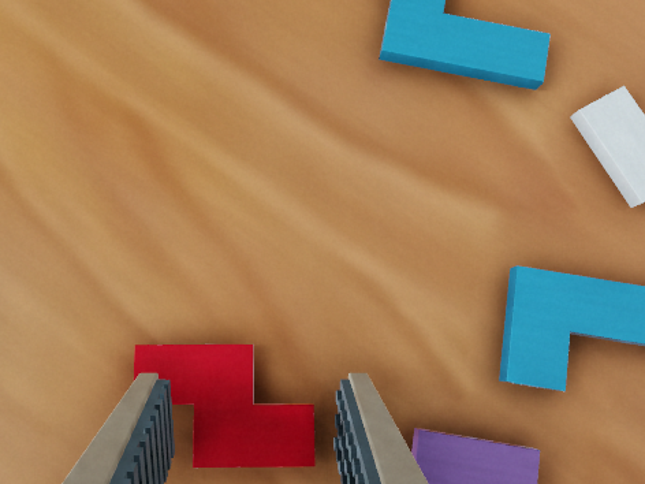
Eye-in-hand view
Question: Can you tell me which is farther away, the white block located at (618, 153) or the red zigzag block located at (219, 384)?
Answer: white block

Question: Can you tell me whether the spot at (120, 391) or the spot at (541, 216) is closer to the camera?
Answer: spot at (120, 391)

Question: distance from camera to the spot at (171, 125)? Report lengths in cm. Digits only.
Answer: 14.1

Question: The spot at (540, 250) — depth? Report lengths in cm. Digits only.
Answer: 14.4

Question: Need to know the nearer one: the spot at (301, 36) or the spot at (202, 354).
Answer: spot at (202, 354)

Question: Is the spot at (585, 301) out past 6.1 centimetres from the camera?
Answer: Yes

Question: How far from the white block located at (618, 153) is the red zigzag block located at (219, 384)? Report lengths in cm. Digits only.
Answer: 12.1

